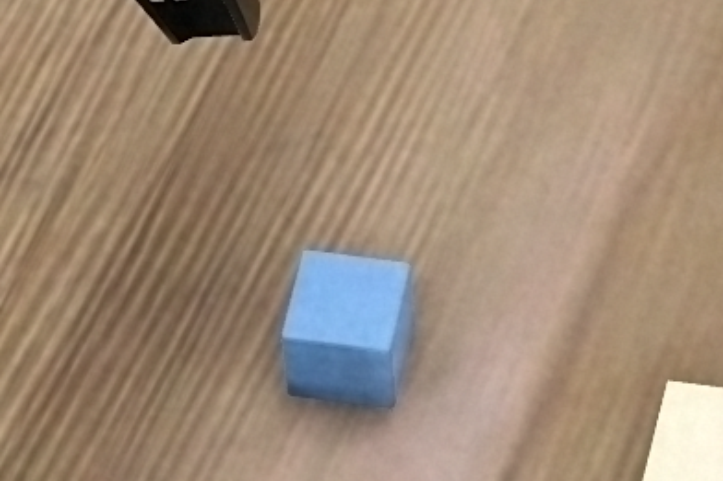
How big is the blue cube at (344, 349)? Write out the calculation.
True size ≈ 3.8 cm
Edge pixels: (338, 401), (357, 256)
Apparent size = √((357 - 338)² + (401 - 256)²) = 146 px
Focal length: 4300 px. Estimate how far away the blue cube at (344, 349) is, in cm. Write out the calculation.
Depth = focal length · true size / apparent size = 4300 · 3.8 / 146 = 111.9 cm
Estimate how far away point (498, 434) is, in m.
1.110
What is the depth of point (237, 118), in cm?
117.9
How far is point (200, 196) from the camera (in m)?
1.162
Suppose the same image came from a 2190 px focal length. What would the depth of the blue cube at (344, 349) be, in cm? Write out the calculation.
Depth = focal length · true size / apparent size = 2190 · 3.8 / 146 = 57.0 cm
